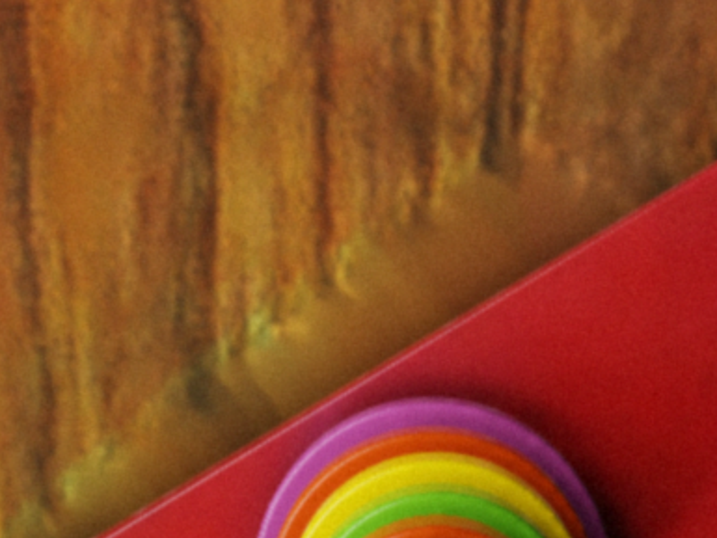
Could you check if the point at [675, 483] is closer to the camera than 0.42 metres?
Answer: Yes.
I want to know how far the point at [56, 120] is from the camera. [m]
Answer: About 0.198 metres.
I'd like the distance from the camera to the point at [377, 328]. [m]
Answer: About 0.195 metres.
